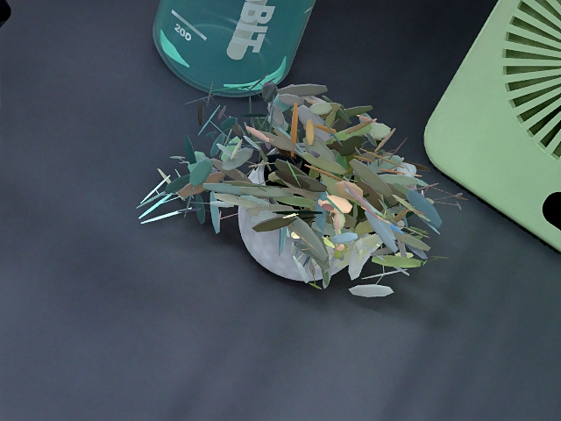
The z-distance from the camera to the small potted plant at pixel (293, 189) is 76 centimeters.
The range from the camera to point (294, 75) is 92 centimeters.
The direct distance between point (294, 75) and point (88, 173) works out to 15 centimeters.
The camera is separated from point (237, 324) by 78 centimeters.
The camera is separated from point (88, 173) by 82 centimeters.
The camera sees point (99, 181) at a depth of 82 centimeters.
